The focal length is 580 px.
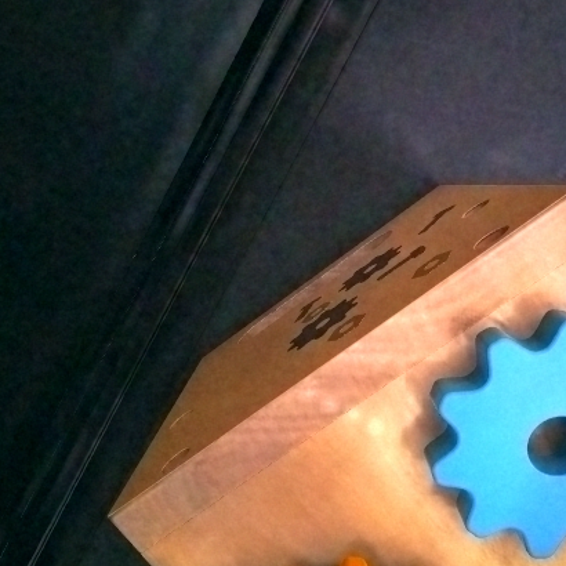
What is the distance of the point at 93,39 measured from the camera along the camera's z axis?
0.792 ft

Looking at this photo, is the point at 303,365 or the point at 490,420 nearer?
the point at 490,420

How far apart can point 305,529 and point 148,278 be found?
13.8cm

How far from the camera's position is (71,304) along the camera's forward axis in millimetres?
260

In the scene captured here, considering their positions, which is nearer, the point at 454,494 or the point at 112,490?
the point at 454,494

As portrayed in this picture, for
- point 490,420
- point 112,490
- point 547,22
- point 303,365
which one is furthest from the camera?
point 112,490

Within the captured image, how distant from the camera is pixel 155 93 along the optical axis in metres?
0.243

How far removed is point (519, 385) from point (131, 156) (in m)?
0.188

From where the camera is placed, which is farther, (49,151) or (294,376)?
(49,151)

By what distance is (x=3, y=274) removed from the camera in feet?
0.852

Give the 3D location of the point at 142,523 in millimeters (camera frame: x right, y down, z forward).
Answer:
(-32, 56, 134)

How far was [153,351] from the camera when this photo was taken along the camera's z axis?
0.860ft

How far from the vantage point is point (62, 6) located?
0.787 feet

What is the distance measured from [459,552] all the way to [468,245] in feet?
0.237

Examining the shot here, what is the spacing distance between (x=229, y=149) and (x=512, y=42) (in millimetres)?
120

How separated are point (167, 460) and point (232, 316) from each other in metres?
0.117

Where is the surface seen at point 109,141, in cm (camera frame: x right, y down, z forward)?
(-7.1, -5.8, 24.8)

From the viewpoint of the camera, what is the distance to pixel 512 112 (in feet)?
0.774

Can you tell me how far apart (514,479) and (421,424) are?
0.022 meters

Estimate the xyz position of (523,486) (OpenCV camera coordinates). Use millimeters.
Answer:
(51, 43, 119)

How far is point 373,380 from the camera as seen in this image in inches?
4.95

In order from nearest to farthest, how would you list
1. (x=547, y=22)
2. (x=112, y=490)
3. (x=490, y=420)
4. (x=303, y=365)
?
(x=490, y=420), (x=303, y=365), (x=547, y=22), (x=112, y=490)

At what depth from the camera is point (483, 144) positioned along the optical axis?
0.239 m
